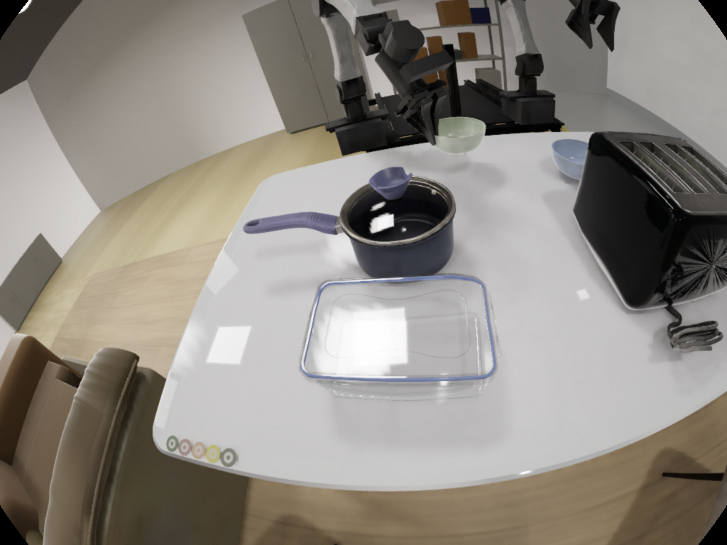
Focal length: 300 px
Between the clear plastic kitchenware at (369, 329) and the dark blue saucepan at (406, 262), the lens is nearest to the clear plastic kitchenware.
Taking depth into account, the dark blue saucepan at (406, 262) and the cookware at (386, 204) are 8.3 cm apart.
The depth of the green bowl at (466, 138) is 50.3 cm.
